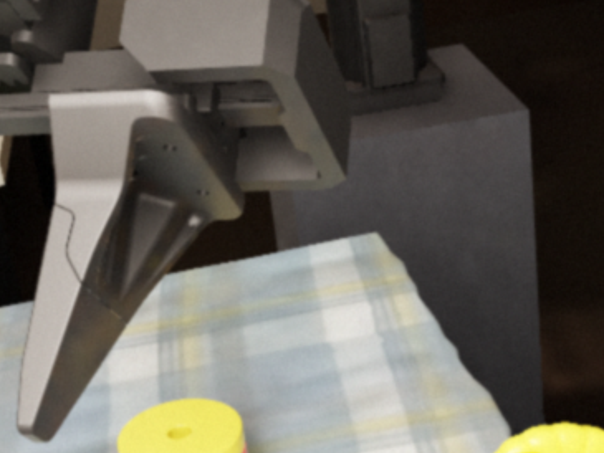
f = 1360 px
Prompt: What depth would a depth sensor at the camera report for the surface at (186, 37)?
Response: In this image, the depth of the surface at (186, 37) is roughly 29.2 cm.

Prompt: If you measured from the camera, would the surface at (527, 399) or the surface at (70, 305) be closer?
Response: In this photo, of the surface at (527, 399) and the surface at (70, 305), the one closer to the camera is the surface at (70, 305).

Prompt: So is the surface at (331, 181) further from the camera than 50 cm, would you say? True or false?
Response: false

